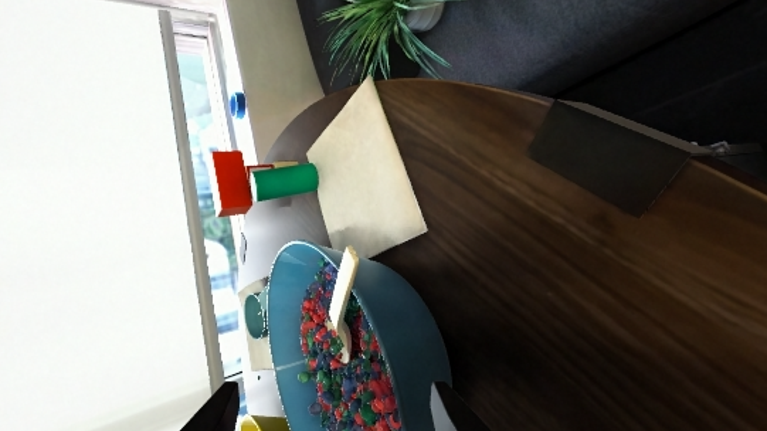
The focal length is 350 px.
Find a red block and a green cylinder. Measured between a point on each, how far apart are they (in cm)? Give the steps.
Red block: at (226, 175), depth ~ 33.5 cm
Green cylinder: at (262, 182), depth ~ 31.5 cm
Offset across the image ~ 4.0 cm
Depth offset = 33.5 - 31.5 = 2.0 cm
Total distance = sqrt(offset across the image**2 + depth offset**2) = sqrt(4.0**2 + 2.0**2) = 4.5 cm
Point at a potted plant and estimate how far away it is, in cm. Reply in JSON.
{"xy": [417, 2], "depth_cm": 87.5}
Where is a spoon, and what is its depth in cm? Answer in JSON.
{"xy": [340, 285], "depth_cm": 18.3}
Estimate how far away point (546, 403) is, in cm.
16.7
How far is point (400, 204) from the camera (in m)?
0.241
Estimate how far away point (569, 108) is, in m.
0.148
